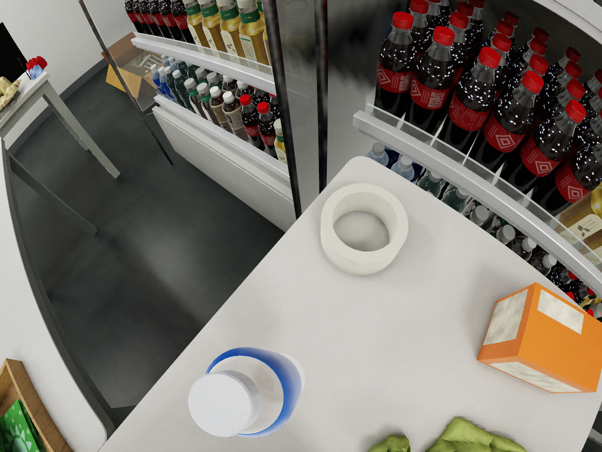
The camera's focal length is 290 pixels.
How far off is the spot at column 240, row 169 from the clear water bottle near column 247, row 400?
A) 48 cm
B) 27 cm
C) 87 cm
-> C
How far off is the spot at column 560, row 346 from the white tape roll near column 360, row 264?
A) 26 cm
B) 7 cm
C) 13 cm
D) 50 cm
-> A
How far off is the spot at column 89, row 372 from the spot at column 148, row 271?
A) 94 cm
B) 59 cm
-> B
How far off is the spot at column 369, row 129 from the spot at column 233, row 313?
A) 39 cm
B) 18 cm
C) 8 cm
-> A
